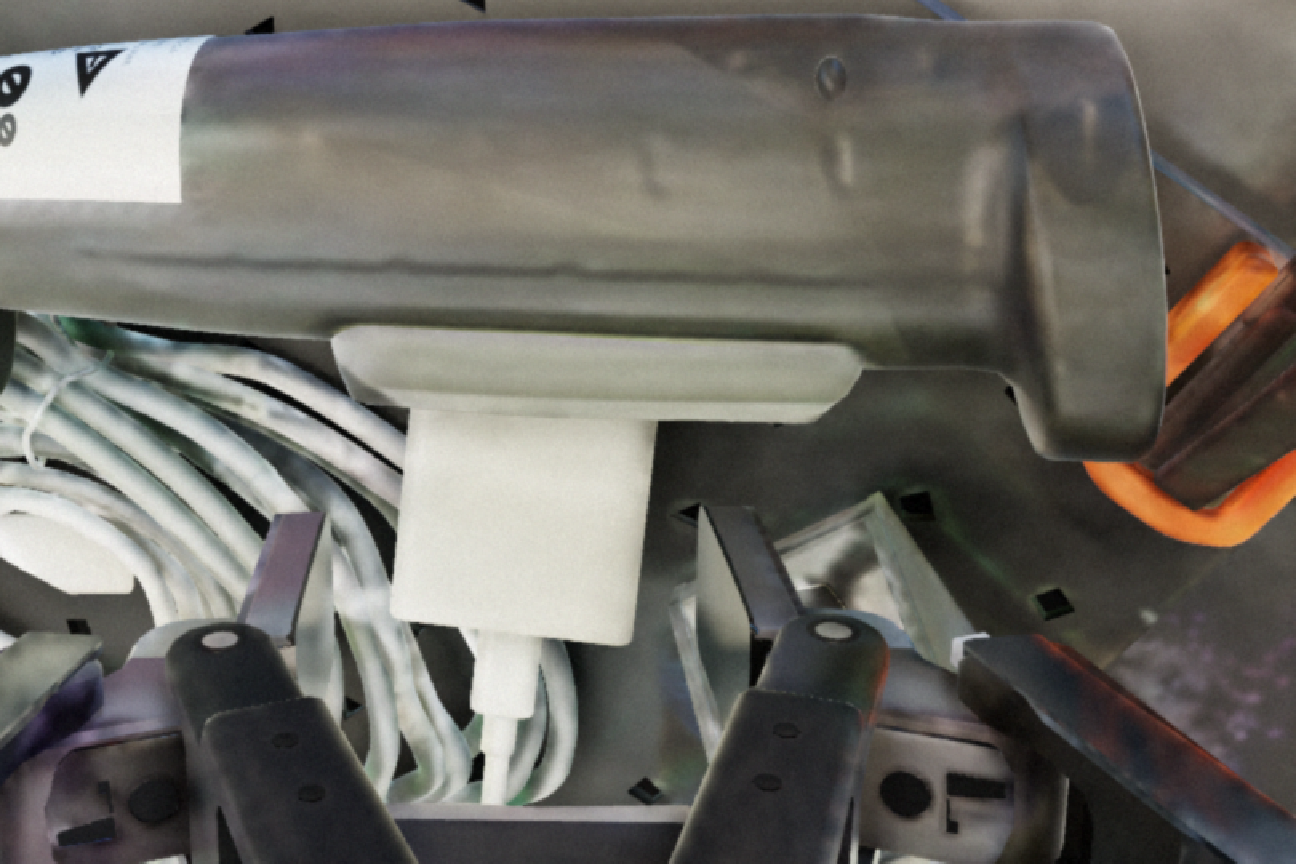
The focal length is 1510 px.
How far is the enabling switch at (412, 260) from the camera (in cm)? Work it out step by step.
Actual size ≈ 5.2 cm
Endpoints: (408, 407), (419, 24)
Size in the image = √((419 - 408)² + (407 - 24)²) = 383 px
Depth = focal length × actual size / size in the image = 1510 × 5.2 / 383 = 20.5 cm
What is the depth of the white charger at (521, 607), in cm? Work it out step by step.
Actual size ≈ 3.6 cm
Endpoints: (392, 595), (633, 619)
Size in the image = √((633 - 392)² + (619 - 595)²) = 242 px
Depth = focal length × actual size / size in the image = 1510 × 3.6 / 242 = 22.5 cm
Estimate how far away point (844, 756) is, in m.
0.133
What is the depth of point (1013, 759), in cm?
15.4
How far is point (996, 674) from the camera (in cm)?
15.4
